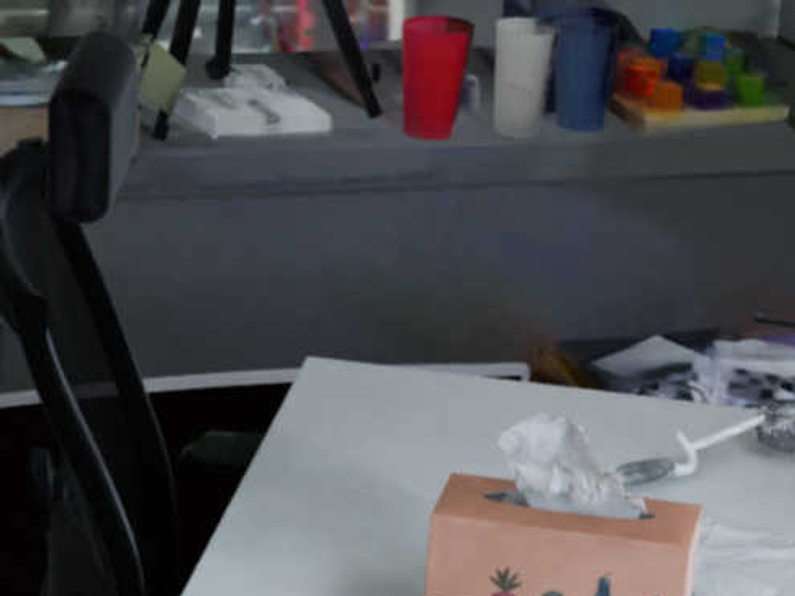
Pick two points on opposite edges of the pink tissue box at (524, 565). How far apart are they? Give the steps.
True span ≈ 24.3 cm
Edge pixels: (427, 553), (693, 588)
Span in pixels = √((693 - 427)² + (588 - 553)²) = 268 px
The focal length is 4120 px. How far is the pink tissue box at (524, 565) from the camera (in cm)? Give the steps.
Distance = focal length × true span / span in pixels = 4120 × 24.3 / 268 = 373.6 cm
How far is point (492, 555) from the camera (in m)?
3.716
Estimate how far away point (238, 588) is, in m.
3.821
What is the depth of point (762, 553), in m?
4.030
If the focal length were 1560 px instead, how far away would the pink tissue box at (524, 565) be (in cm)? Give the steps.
Distance = focal length × true span / span in pixels = 1560 × 24.3 / 268 = 141.4 cm
